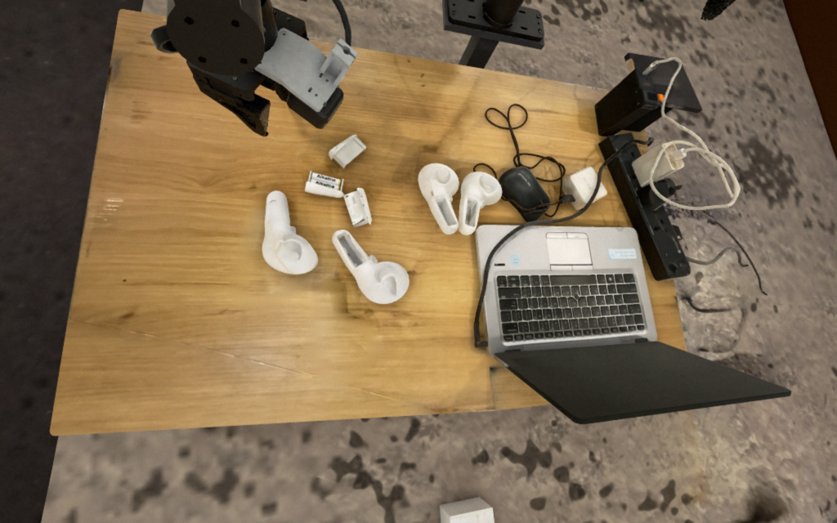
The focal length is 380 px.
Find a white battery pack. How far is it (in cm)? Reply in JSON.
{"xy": [328, 186], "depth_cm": 56.7}
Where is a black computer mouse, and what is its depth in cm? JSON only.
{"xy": [525, 181], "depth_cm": 64.1}
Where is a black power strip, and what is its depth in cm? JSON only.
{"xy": [658, 226], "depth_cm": 69.5}
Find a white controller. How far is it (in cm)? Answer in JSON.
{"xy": [382, 279], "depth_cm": 52.3}
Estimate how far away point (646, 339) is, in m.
0.643
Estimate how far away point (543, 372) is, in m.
0.494
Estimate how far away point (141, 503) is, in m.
0.592
